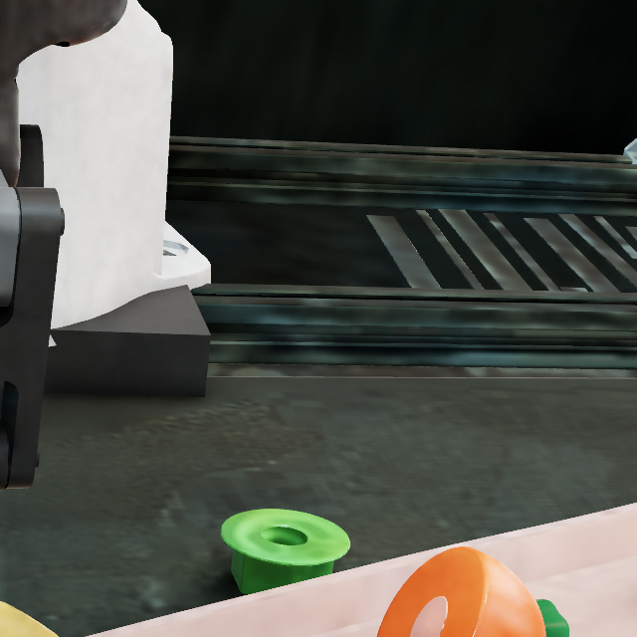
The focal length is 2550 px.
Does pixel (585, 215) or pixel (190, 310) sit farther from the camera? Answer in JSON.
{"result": "pixel (585, 215)"}
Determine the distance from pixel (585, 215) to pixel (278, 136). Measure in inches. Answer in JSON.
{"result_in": 5.1}
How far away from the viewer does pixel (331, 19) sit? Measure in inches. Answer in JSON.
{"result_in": 40.0}
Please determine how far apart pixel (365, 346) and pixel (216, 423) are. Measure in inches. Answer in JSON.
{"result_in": 3.1}
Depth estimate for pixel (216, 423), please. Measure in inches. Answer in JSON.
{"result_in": 29.5}
